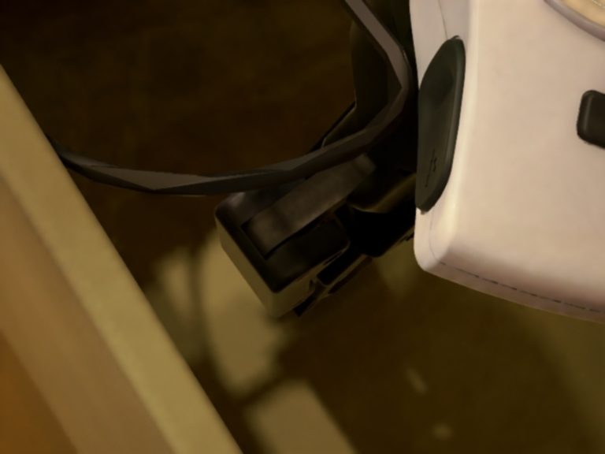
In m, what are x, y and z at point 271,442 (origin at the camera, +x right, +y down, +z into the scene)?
(-0.010, 0.070, 0.503)

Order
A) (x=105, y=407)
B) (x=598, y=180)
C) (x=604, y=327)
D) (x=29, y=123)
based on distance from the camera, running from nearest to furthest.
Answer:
(x=598, y=180) → (x=29, y=123) → (x=105, y=407) → (x=604, y=327)

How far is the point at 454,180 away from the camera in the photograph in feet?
0.919

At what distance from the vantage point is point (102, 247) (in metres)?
0.317

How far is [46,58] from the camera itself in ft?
1.645

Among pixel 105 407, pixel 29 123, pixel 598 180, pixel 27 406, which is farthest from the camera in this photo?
pixel 27 406

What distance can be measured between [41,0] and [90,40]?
0.066ft

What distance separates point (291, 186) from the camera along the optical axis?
38.8 centimetres

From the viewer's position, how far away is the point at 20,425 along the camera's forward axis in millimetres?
409

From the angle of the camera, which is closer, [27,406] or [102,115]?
[27,406]

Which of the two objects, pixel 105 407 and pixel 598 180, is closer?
pixel 598 180

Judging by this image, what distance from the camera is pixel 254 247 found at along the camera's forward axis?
38.2cm

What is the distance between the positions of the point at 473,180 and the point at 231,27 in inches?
10.30

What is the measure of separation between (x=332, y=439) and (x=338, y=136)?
15.8cm

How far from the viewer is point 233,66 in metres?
0.526

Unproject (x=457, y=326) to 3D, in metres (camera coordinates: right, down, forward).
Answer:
(0.053, 0.034, 0.537)

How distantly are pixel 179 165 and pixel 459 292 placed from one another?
4.26 inches

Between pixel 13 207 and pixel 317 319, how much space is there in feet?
0.698

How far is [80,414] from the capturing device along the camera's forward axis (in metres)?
0.357

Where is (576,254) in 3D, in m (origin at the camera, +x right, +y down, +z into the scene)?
(0.050, 0.005, 0.282)

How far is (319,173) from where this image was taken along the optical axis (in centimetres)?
38.6

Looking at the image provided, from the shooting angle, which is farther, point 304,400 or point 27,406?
point 304,400

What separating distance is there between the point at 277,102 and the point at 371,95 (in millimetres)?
166
